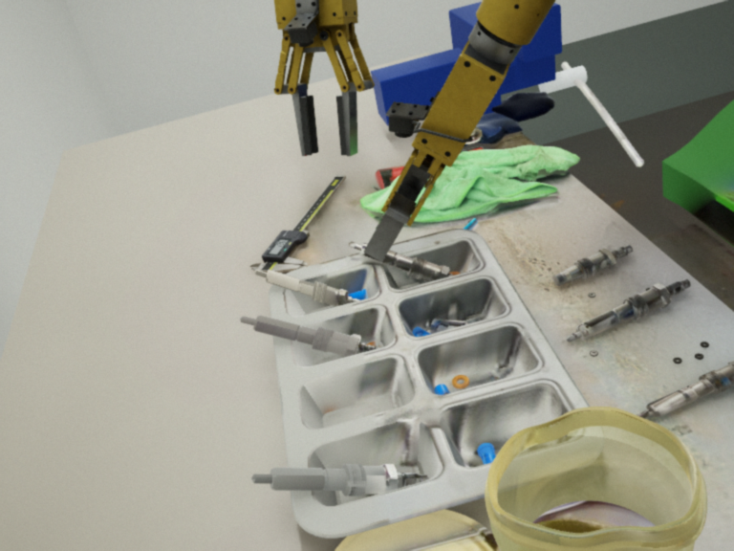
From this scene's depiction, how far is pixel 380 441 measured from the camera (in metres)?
0.58

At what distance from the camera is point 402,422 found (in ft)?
1.88

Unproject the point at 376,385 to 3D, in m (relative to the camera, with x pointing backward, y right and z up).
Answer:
(-0.645, 0.008, -0.099)

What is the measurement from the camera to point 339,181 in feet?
3.31

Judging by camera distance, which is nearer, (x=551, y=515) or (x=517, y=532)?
(x=517, y=532)

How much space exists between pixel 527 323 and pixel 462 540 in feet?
0.69

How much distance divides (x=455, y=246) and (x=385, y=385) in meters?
0.20

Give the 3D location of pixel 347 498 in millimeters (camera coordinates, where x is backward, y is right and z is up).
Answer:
(-566, -15, -176)

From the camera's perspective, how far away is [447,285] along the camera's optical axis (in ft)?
2.33

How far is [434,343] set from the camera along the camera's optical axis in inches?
25.29

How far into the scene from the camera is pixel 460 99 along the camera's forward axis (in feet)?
1.92

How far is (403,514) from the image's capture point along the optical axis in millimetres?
502

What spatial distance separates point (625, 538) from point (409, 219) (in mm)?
357

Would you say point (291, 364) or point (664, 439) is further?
point (291, 364)

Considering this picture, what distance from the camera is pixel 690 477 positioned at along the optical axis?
0.42m

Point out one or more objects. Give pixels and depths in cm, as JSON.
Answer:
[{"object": "steel injector", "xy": [654, 300], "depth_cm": 67.0}]

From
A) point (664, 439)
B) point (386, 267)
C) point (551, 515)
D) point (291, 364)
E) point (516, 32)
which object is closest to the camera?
point (664, 439)

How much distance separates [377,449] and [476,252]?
0.849 feet
